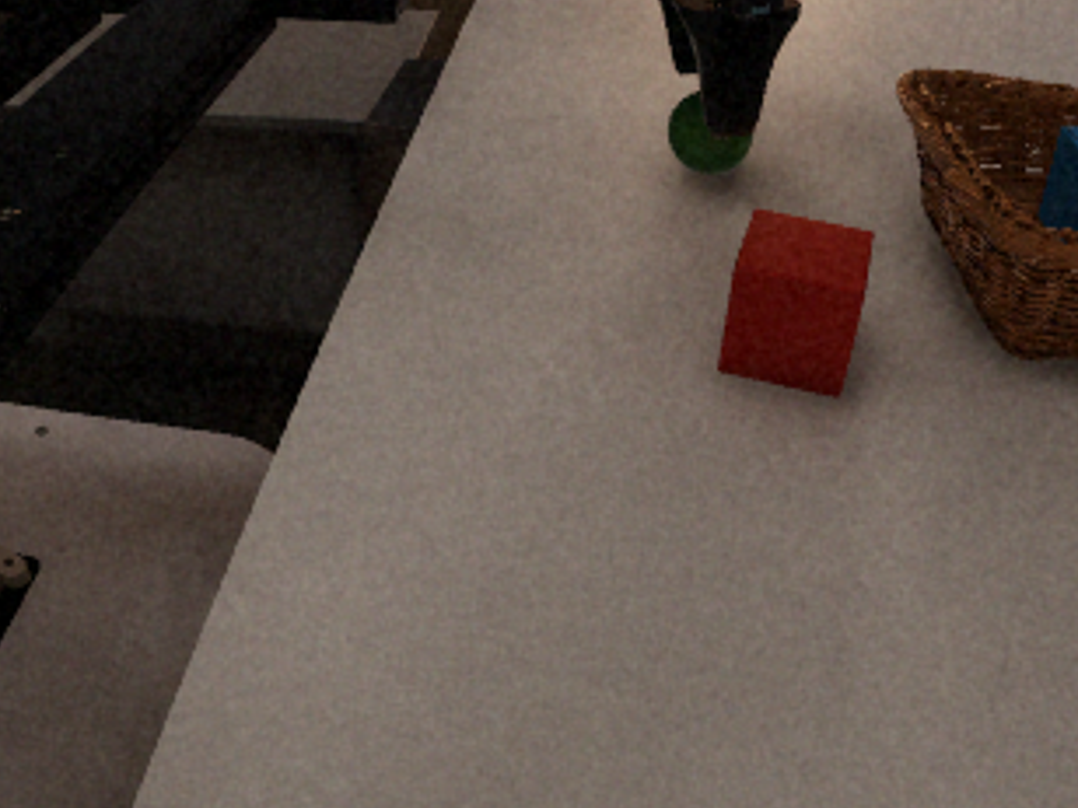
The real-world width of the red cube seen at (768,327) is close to 4.9 centimeters.
